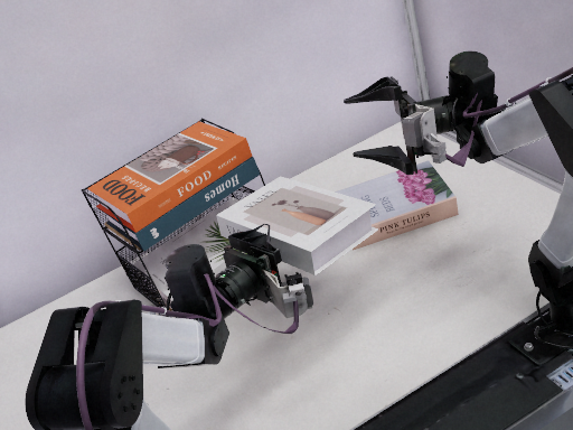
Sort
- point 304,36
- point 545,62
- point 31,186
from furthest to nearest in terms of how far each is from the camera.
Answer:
point 304,36, point 31,186, point 545,62

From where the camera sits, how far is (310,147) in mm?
1654

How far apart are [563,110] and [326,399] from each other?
0.551 m

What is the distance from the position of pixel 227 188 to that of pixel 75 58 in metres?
0.405

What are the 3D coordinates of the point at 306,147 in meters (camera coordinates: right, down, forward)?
(0.048, -0.167, 1.648)

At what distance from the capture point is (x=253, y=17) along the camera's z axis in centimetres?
145.3

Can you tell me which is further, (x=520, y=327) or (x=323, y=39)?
(x=323, y=39)

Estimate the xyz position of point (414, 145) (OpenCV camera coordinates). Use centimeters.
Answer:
(18.4, -10.1, 96.4)

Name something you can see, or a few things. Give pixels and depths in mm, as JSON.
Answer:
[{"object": "white book", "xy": [331, 225], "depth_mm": 1040}, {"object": "black wire shelf", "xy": [139, 283], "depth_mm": 1366}, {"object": "orange book", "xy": [179, 167], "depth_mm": 1250}, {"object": "dark teal book", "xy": [197, 202], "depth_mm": 1239}]

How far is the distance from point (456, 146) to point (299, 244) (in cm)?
66.0

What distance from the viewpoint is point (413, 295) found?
1.168 metres

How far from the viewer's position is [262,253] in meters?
0.976

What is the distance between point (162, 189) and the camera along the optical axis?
119.6cm

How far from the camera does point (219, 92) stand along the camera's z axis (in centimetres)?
149.0

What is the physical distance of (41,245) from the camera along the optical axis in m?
1.455

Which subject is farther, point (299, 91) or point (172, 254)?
point (299, 91)

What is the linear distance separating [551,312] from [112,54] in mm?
952

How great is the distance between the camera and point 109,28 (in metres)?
1.332
